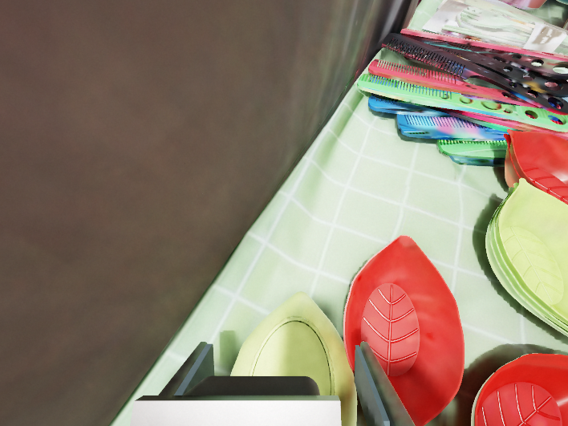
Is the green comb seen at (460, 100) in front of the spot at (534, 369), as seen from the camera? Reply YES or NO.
NO

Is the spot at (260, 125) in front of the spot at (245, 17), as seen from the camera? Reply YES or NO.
NO

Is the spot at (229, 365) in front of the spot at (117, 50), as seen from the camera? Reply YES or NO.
NO

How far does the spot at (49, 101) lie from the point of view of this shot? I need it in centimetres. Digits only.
6.0

